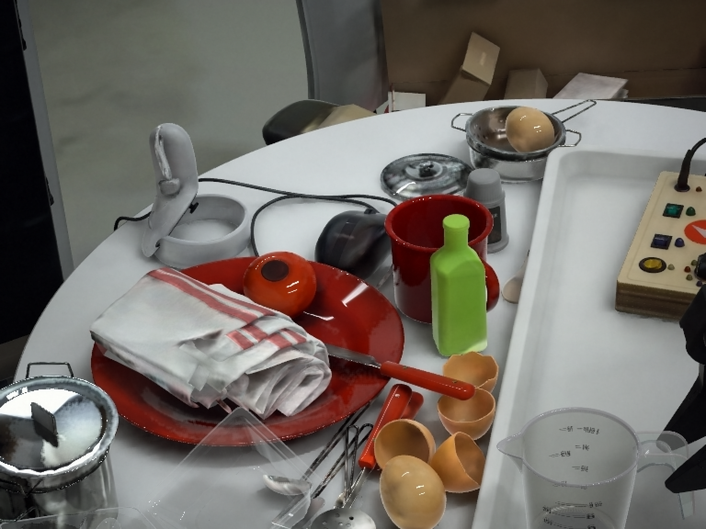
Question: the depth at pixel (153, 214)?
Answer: About 1.44 meters

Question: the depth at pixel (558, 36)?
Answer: About 1.97 meters

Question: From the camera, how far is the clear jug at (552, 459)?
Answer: About 1.10 meters

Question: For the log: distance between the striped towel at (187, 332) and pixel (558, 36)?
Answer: About 0.92 meters

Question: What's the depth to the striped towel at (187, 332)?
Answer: About 1.21 meters

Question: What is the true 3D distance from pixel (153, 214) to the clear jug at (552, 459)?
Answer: About 0.51 meters

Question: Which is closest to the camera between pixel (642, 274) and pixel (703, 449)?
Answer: Pixel (703, 449)

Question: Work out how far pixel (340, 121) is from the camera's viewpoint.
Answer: About 1.74 meters

